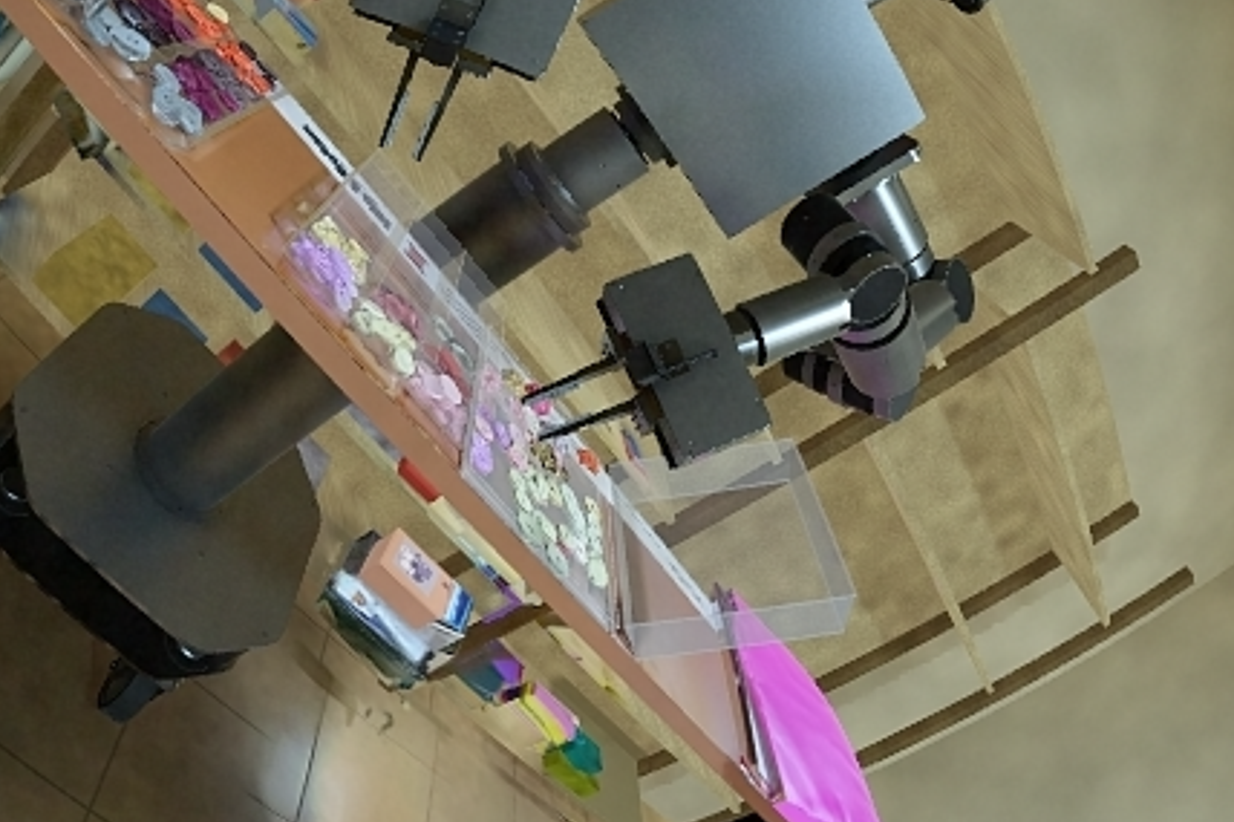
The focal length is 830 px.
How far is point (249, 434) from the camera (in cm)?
112.7
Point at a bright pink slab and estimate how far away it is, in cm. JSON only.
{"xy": [834, 797], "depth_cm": 79.0}
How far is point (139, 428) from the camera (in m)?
1.22
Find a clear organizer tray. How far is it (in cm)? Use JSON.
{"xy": [376, 229], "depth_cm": 58.2}
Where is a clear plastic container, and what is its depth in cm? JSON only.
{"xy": [730, 514], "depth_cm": 79.2}
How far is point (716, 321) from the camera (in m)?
0.60
